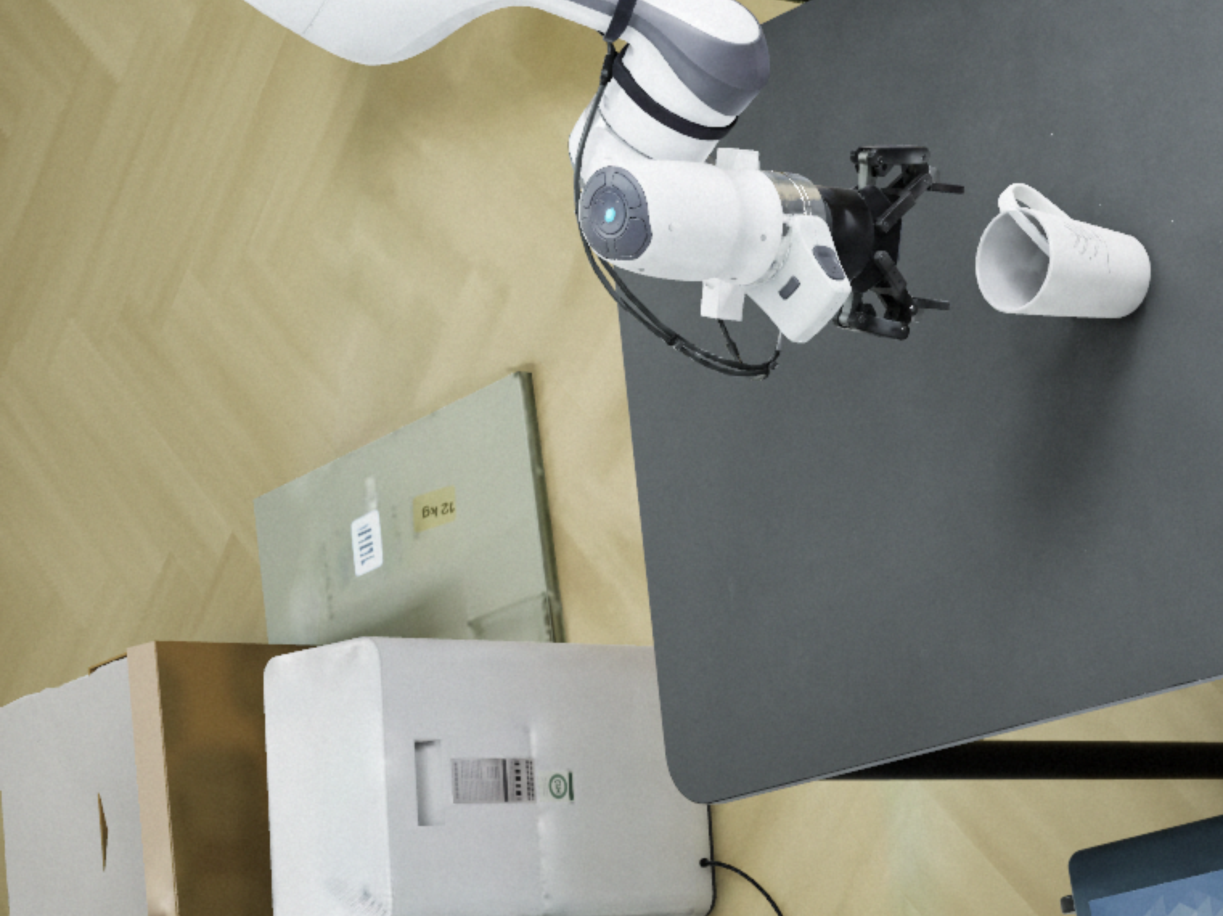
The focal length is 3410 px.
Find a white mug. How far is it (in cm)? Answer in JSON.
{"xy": [1106, 282], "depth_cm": 274.8}
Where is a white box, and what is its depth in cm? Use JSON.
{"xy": [413, 826], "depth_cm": 393.8}
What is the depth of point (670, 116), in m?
2.498
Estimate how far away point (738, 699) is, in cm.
311.7
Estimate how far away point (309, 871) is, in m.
4.017
